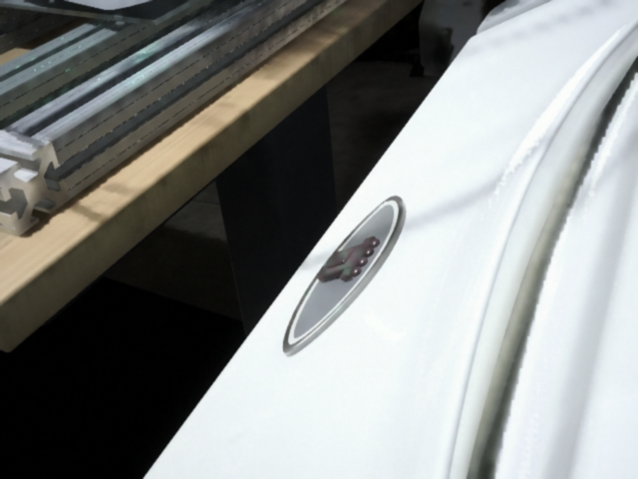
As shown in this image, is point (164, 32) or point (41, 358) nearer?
point (164, 32)

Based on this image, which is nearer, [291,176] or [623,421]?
[623,421]

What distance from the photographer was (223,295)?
163.3 cm

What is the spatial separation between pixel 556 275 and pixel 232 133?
283mm

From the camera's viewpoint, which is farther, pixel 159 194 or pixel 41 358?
pixel 41 358

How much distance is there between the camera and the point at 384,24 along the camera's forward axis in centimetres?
62.6

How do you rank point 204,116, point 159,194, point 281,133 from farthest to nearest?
1. point 281,133
2. point 204,116
3. point 159,194

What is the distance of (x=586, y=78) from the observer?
11.18 inches

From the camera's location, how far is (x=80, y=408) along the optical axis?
3.346 feet

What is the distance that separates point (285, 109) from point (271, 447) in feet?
1.142

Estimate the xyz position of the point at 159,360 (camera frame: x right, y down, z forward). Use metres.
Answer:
(-0.234, 0.177, 1.083)

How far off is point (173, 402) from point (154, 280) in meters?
0.723

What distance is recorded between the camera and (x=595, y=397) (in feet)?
0.494

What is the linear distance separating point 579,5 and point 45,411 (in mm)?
885

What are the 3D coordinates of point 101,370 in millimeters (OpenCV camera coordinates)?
(-317, 191, 1076)

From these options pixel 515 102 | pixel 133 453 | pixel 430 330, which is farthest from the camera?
pixel 133 453

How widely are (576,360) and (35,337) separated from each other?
1.104 meters

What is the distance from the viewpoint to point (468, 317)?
0.603ft

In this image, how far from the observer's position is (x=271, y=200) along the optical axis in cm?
56.5

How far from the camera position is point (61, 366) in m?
1.090

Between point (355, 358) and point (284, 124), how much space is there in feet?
1.168

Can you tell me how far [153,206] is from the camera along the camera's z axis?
16.32 inches

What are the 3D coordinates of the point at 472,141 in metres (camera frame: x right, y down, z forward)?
(0.066, -0.043, 0.321)
